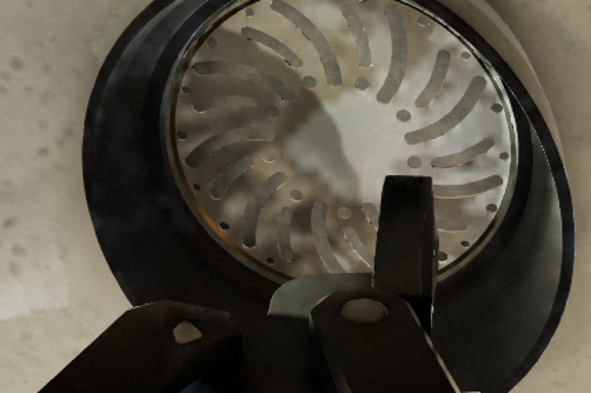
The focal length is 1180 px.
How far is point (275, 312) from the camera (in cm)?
13.5
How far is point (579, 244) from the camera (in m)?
0.232
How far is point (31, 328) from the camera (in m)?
0.263
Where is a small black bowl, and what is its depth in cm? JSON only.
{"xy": [474, 301], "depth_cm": 22.5}
